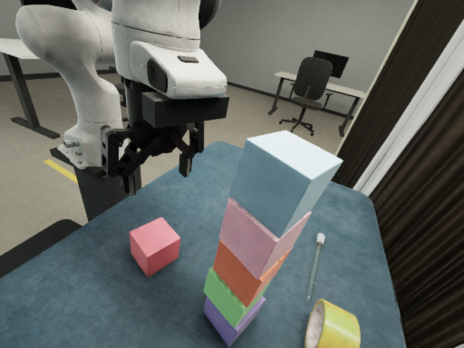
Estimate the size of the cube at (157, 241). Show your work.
Actual span: about 10.0 cm
Edges: (134, 258), (174, 231)
Apparent span = sqrt((174 - 134)^2 + (258 - 231)^2) = 48 px
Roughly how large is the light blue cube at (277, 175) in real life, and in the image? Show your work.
Actual span: about 9.4 cm
Edges: (252, 215), (302, 138)
Apparent span = sqrt((302 - 252)^2 + (215 - 138)^2) = 92 px
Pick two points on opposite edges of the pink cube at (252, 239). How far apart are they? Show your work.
Actual span: about 9.2 cm
Edges: (219, 234), (292, 247)
Apparent span = sqrt((292 - 219)^2 + (247 - 234)^2) = 74 px
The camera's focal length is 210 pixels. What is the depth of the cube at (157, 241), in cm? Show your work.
Distance = focal length * actual span / apparent span = 210 * 10.0 / 48 = 43.8 cm
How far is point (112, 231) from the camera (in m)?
0.481
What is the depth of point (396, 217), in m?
0.716
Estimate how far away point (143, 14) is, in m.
0.182
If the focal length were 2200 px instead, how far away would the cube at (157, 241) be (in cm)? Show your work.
Distance = focal length * actual span / apparent span = 2200 * 10.0 / 48 = 458.3 cm
